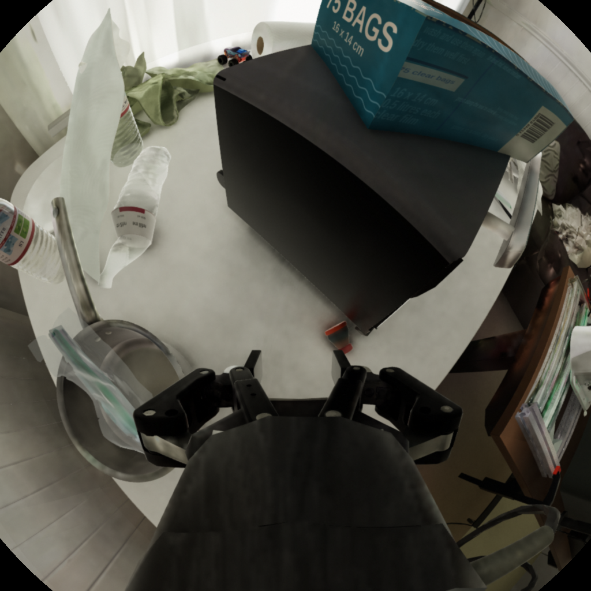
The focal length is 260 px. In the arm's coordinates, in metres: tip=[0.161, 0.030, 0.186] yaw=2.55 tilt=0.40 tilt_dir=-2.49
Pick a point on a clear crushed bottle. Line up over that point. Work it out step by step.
Clear crushed bottle: pixel (139, 198)
Spot straight below the gripper: (284, 361)
Gap right in the picture ≈ -0.184 m
Gap up in the picture ≈ 0.181 m
Picture right, in the arm's axes = (cos(yaw), sin(yaw)) = (cos(2.55), sin(2.55)) = (-0.830, 0.558)
Picture up, in the arm's axes = (-sin(yaw), cos(yaw)) = (-0.558, -0.830)
Move = gap right × picture right + gap up × picture up = -0.184 × (-0.830, 0.558) + 0.181 × (-0.558, -0.830) = (0.052, -0.253) m
Goal = tip + move = (0.161, 0.030) + (0.052, -0.253) = (0.213, -0.223) m
Length of the move = √(0.052² + (-0.253)²) = 0.258 m
Lined up to begin with (within 0.02 m)? 0.258 ≥ 0.02, so no
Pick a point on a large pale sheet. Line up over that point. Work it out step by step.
Large pale sheet: pixel (83, 175)
Spot straight below the gripper: (284, 361)
Gap right in the picture ≈ -0.252 m
Gap up in the picture ≈ 0.190 m
Picture right, in the arm's axes = (cos(yaw), sin(yaw)) = (cos(2.55), sin(2.55)) = (-0.830, 0.558)
Picture up, in the arm's axes = (-sin(yaw), cos(yaw)) = (-0.558, -0.830)
Move = gap right × picture right + gap up × picture up = -0.252 × (-0.830, 0.558) + 0.190 × (-0.558, -0.830) = (0.103, -0.298) m
Goal = tip + move = (0.161, 0.030) + (0.103, -0.298) = (0.264, -0.268) m
Length of the move = √(0.103² + (-0.298)²) = 0.315 m
Lined up to begin with (within 0.02 m)? 0.315 ≥ 0.02, so no
